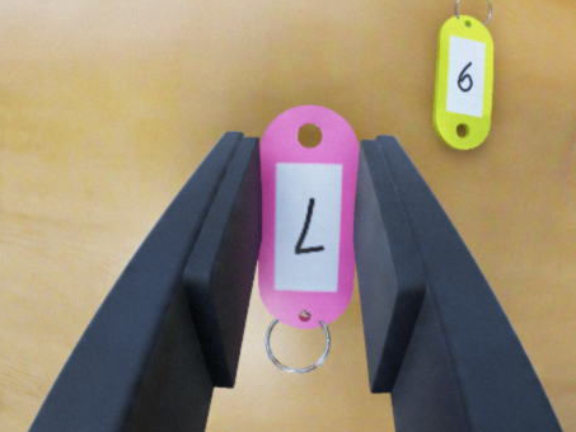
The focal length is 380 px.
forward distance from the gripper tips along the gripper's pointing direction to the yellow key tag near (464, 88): 6 cm.
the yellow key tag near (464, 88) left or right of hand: Right.
